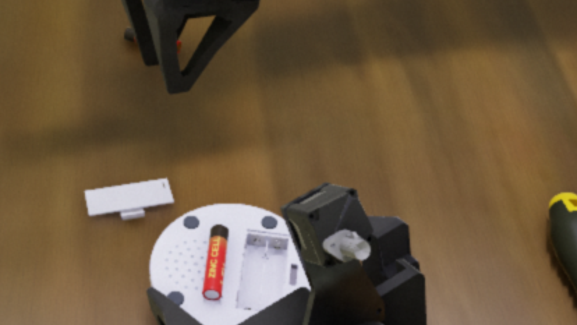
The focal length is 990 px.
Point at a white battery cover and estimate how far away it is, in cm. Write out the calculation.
Position in the image: (109, 202)
Edge pixels: (88, 208), (171, 195)
Span in the image = √((171 - 88)² + (208 - 195)²) = 84 px
Real span ≈ 5.2 cm
Depth = focal length · real span / span in the image = 990 · 5.2 / 84 = 61.3 cm
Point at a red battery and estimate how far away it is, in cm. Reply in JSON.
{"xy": [211, 276], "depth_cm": 51.1}
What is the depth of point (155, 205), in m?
0.620
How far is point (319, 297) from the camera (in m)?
0.422
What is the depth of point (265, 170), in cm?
64.1
